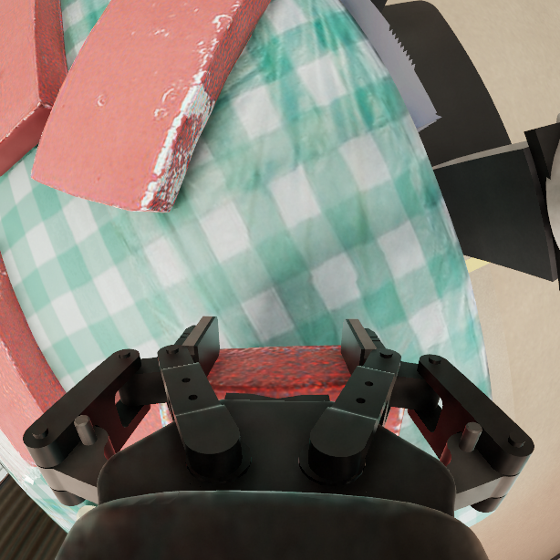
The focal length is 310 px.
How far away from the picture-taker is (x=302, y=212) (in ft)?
0.728

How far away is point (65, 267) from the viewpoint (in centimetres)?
23.4

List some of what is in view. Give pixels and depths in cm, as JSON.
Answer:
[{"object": "red brick", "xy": [5, 115], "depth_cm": 15.9}]

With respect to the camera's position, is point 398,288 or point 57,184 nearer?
point 57,184

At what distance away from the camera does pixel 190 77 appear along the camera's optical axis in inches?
6.30

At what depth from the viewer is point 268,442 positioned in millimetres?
66

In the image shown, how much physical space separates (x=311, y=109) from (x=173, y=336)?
20.7 cm

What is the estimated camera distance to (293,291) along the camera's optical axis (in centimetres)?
23.4

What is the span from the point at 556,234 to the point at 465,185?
0.501ft

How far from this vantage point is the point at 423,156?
0.209 meters

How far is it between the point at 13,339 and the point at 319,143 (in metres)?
0.324

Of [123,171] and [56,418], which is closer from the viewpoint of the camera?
[56,418]

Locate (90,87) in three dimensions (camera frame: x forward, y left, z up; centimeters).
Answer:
(15.8, 13.4, 13.7)

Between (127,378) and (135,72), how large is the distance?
7.44 inches

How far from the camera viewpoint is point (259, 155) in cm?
21.3

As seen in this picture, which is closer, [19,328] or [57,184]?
[57,184]

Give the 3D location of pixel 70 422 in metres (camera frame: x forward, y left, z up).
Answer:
(0.063, 0.057, -0.037)

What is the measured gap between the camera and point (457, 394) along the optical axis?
7.9 cm
